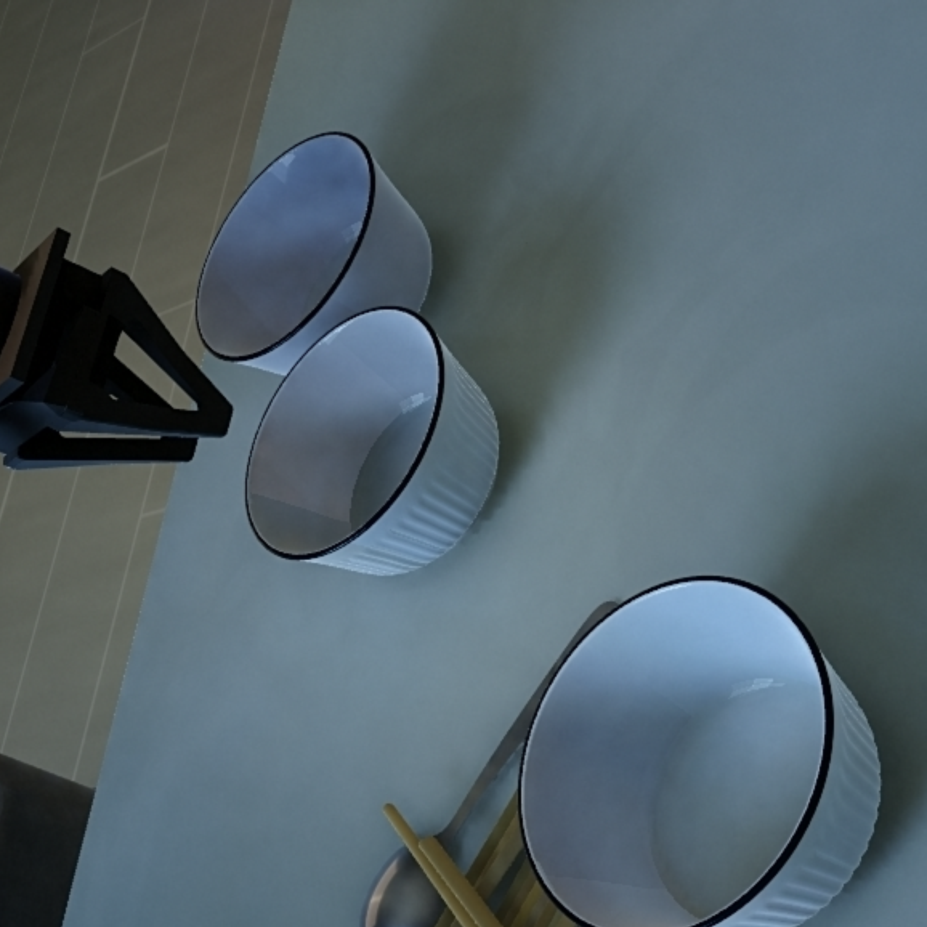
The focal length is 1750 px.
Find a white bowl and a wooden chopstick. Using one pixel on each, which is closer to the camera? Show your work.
White bowl: at (363, 485), depth ≈ 76.4 cm
Wooden chopstick: at (445, 866), depth ≈ 62.3 cm
Comparison: 62.3 < 76.4
Answer: wooden chopstick
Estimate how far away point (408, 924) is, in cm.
63.7
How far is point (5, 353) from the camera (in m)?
0.671
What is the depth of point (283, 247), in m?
0.846
